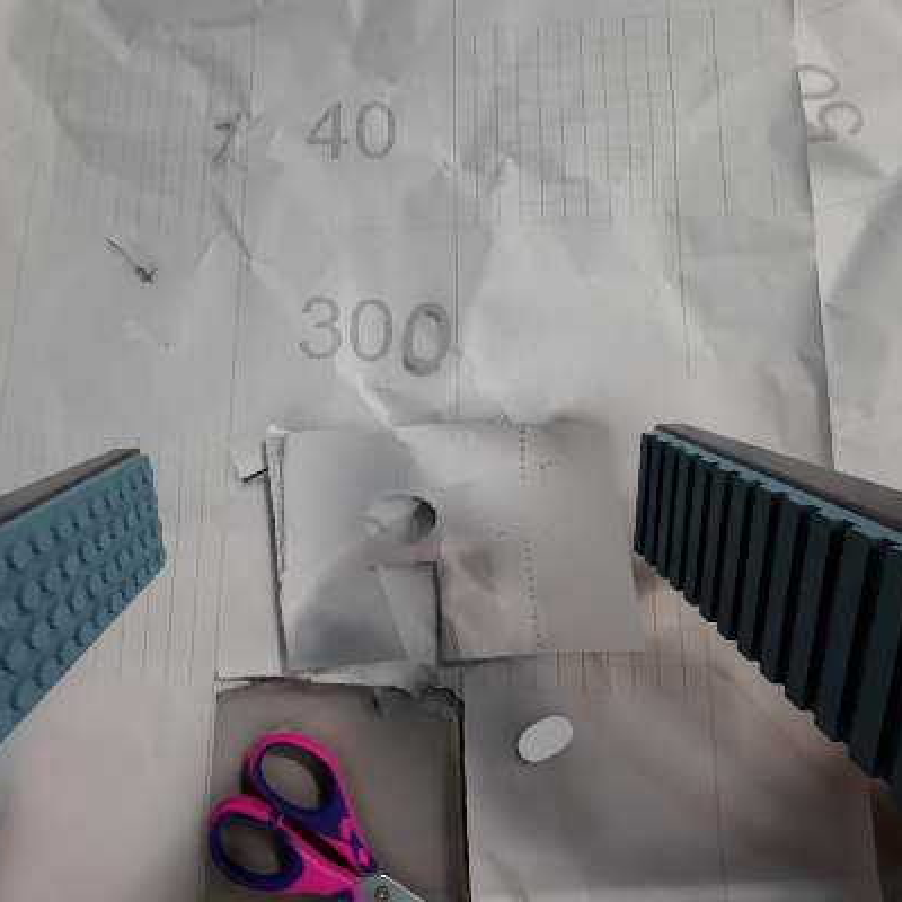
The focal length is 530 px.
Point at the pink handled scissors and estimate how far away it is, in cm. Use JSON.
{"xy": [337, 833], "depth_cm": 20.1}
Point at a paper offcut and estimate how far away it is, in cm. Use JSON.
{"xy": [546, 515], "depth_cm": 22.5}
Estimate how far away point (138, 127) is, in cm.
26.1
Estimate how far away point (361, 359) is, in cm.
24.0
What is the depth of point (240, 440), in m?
0.233
